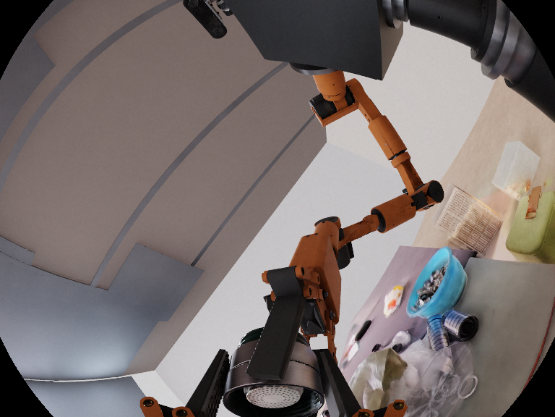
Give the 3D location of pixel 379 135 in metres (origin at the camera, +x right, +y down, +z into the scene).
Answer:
(0.278, -0.199, 0.507)

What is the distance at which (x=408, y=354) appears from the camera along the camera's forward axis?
509 millimetres

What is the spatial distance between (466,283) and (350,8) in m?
0.82

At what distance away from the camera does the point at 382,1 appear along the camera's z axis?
15.4cm

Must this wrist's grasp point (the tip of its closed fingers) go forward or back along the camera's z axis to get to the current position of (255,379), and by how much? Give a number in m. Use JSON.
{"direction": "back", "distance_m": 0.046}

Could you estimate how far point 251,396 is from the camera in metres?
0.10

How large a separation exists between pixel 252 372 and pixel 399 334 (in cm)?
100.1

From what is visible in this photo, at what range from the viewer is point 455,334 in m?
0.34

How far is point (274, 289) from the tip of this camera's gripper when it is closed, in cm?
5.6

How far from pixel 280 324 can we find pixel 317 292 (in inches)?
2.14

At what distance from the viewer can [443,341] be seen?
0.38 meters

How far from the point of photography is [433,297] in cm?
49.6

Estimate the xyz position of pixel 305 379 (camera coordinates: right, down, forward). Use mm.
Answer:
(17, 101, 96)

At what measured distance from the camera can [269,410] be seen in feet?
0.37

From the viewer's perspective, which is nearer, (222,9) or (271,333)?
(271,333)

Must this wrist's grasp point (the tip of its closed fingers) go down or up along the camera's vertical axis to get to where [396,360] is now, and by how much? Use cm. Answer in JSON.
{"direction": "down", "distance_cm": 24.8}

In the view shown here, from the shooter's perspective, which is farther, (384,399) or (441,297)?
(441,297)

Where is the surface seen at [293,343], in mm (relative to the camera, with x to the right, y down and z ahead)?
(9, 82, 109)

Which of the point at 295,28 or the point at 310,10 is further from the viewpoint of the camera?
the point at 295,28

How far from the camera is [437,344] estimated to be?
37.6 centimetres

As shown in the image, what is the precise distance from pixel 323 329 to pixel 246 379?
10.3cm

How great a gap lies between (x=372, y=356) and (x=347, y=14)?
2.287 feet

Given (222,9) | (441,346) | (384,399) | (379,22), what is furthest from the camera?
(441,346)

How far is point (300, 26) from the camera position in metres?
0.25

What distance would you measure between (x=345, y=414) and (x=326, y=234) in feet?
0.67

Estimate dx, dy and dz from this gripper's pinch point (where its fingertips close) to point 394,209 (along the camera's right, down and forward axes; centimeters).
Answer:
(24.5, -11.4, 25.0)

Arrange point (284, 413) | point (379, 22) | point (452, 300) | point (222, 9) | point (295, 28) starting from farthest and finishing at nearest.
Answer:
point (452, 300) > point (222, 9) > point (295, 28) > point (379, 22) > point (284, 413)
